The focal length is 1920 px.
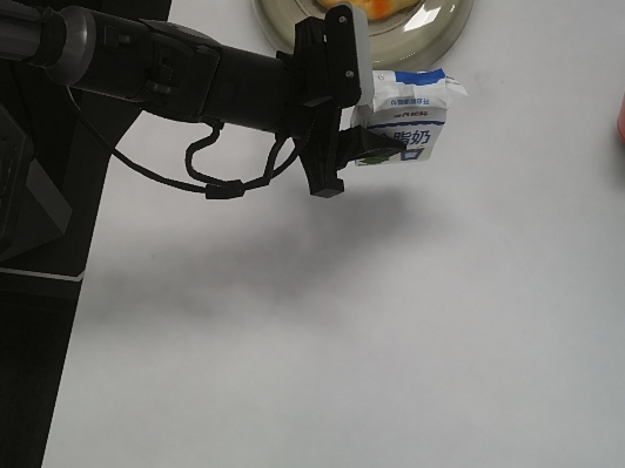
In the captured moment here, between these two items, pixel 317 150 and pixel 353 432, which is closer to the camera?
pixel 317 150

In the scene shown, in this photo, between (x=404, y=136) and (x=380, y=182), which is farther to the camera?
(x=380, y=182)

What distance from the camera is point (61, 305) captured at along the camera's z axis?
2.28m

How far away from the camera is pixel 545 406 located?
165.1 centimetres

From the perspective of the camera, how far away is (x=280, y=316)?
168.8 cm

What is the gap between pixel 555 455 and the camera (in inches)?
64.56

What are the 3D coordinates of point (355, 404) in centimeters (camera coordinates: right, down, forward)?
(3.7, 14.7, 166.3)

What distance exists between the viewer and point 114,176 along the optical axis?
5.680ft

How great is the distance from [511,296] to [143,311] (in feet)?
1.06

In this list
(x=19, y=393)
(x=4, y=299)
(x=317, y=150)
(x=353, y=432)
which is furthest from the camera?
(x=19, y=393)

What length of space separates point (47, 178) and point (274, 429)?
608 millimetres

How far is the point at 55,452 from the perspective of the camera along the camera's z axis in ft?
5.48

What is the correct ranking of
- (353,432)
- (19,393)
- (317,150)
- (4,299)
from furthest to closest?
(19,393), (4,299), (353,432), (317,150)

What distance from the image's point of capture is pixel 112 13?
2359 mm

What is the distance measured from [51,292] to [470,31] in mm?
743

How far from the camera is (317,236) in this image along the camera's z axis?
1.70m

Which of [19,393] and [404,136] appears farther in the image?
[19,393]

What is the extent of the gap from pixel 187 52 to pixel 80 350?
0.43 meters

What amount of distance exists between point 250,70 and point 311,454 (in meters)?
0.38

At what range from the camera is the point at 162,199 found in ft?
5.65

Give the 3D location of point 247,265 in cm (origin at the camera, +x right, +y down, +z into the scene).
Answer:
(-5.8, 2.8, 170.1)

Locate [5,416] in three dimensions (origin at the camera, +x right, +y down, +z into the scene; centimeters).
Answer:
(-39.0, 23.3, 244.9)

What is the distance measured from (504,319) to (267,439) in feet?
0.76
